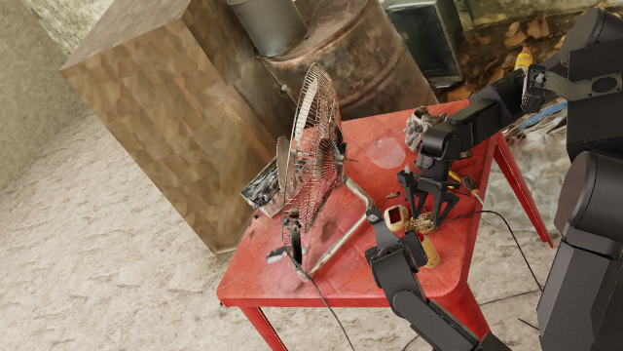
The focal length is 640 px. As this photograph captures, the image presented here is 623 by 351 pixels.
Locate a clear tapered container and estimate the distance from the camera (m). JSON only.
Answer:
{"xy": [377, 151], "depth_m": 1.824}

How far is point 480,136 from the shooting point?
4.696ft

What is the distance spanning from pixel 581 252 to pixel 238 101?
1.64 metres

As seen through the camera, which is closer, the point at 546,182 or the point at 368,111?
the point at 546,182

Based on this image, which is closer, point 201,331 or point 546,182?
point 546,182

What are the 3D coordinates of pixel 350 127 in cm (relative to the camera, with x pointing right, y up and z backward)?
(12.6, 15.5, -205.3)

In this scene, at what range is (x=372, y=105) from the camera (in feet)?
8.39

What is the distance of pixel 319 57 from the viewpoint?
2408mm

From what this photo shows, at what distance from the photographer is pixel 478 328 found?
4.941ft

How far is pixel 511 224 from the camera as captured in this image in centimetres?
227.1

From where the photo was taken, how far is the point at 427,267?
1.46 m

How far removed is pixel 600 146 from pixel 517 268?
125.0 cm

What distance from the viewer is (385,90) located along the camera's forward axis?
2.55 meters

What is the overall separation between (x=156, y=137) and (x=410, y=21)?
4.201 ft

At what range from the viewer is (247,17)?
2.41 metres

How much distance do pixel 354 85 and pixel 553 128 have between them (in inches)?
31.09

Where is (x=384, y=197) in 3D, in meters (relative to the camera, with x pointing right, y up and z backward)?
(0.197, -0.059, -1.716)

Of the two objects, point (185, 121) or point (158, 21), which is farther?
point (185, 121)
